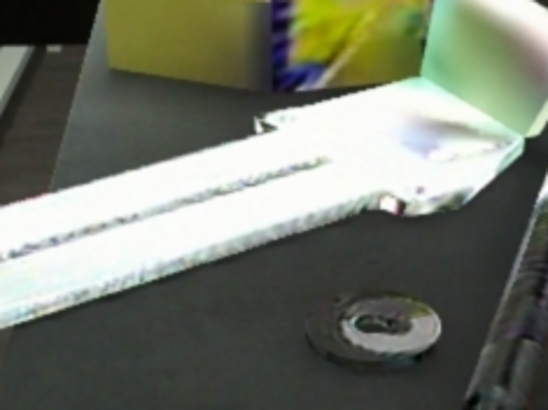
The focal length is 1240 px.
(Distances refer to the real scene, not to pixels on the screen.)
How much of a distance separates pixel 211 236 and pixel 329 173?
0.128 ft

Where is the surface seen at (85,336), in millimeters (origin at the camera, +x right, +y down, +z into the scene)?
(-35, 25, 230)

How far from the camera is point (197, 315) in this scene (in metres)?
0.236

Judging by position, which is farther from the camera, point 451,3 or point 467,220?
point 451,3

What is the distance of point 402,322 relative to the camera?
22.8 centimetres

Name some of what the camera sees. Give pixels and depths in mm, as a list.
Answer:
- pen (514, 387): 196 mm
- washer (336, 324): 228 mm
- white bracket (138, 229): 258 mm

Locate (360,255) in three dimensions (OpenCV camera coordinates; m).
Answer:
(0.018, 0.010, 0.257)

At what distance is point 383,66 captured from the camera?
33.9cm

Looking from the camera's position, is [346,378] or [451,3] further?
[451,3]

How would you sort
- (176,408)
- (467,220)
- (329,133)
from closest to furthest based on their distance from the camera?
(176,408) → (467,220) → (329,133)

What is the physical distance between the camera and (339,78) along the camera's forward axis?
0.338m

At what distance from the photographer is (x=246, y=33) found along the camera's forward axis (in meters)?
0.332

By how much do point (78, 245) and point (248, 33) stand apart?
10.1 cm

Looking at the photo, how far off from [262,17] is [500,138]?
0.239 ft

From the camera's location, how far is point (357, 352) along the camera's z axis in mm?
219

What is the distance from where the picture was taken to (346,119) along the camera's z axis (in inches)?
12.13

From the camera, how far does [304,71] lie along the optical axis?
33.5 centimetres
